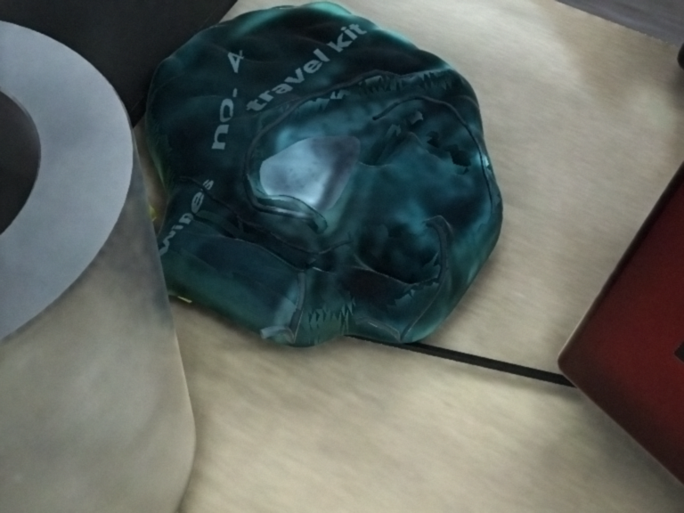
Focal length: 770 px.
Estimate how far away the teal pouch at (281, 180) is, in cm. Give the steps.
Physical span ~ 13.9 cm
Opposite edges: (165, 192), (489, 159)
Span in the image = sqrt((489 - 165)**2 + (192 - 159)**2) = 326 px
Distance from the camera = focal length * physical span / span in the image = 770 * 13.9 / 326 = 32.8 cm
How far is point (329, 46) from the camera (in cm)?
37.2
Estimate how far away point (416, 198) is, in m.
0.321
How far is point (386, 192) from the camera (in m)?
0.321
